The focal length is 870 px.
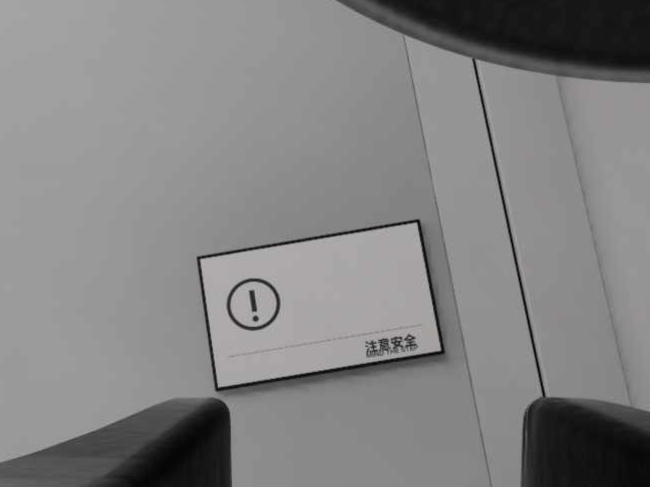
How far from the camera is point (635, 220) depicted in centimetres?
76.4

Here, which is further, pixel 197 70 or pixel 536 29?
pixel 197 70

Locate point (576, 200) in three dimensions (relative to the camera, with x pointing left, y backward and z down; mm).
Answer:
(-220, -763, -37)

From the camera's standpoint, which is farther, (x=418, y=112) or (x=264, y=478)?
(x=418, y=112)

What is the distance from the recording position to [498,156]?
77.3 cm

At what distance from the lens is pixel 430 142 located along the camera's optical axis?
78.3 centimetres

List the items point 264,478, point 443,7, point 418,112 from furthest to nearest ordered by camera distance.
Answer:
point 418,112, point 264,478, point 443,7

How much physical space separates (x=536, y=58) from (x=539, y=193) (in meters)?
0.636

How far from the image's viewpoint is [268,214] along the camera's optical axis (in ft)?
2.544

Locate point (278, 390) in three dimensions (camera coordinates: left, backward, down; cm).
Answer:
(4.0, -74.5, 12.7)

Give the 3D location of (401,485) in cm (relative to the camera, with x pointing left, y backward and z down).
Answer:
(-6.5, -72.6, 20.4)

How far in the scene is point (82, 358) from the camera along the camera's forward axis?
2.480 ft

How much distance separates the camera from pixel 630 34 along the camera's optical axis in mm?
157

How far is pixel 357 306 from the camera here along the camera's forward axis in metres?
0.751

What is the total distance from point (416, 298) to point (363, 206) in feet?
0.311

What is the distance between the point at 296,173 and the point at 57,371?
27.4cm

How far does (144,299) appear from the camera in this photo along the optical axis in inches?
30.09

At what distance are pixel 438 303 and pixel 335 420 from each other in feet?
0.444

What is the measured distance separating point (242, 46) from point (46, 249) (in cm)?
25.8

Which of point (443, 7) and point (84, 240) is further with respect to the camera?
point (84, 240)

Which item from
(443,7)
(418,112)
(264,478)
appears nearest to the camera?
(443,7)

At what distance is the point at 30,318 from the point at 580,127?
0.519 metres

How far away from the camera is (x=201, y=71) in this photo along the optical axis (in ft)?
2.638
